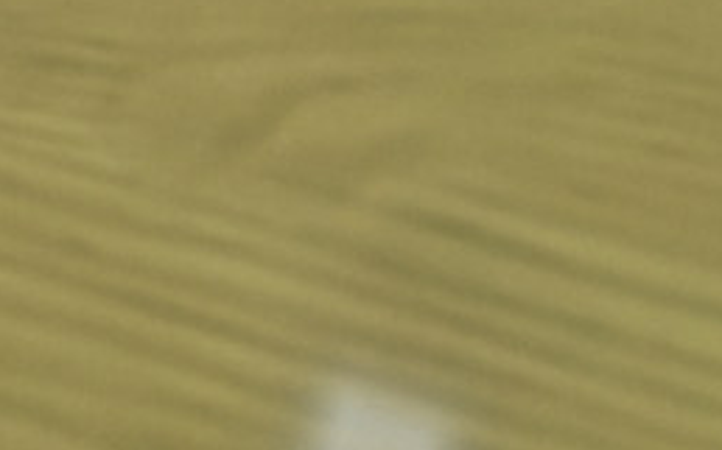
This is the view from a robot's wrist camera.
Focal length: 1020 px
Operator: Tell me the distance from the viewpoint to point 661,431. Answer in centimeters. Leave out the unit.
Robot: 14.7
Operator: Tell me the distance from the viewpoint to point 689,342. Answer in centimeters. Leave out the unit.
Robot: 15.2
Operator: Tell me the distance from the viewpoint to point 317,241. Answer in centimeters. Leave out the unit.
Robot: 15.4
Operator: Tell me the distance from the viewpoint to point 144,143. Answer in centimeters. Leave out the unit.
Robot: 15.9
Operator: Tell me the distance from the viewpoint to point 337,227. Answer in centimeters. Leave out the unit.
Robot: 15.5
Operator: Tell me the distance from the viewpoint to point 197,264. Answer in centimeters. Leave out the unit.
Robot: 15.2
